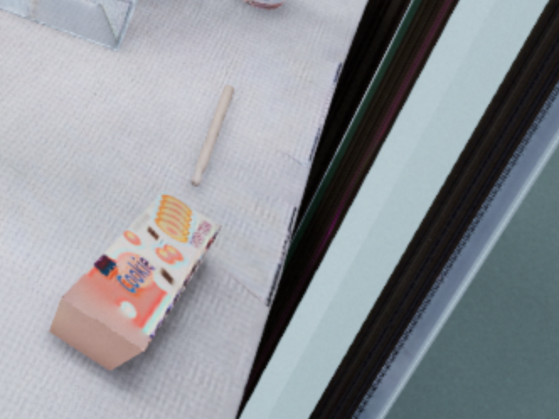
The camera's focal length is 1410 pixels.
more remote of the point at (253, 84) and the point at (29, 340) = the point at (253, 84)
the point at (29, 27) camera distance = 1.9 meters
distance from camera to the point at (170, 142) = 1.9 meters
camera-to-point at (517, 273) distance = 3.1 meters
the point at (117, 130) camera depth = 1.8 meters
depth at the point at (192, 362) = 1.6 meters
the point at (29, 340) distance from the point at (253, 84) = 0.6 meters
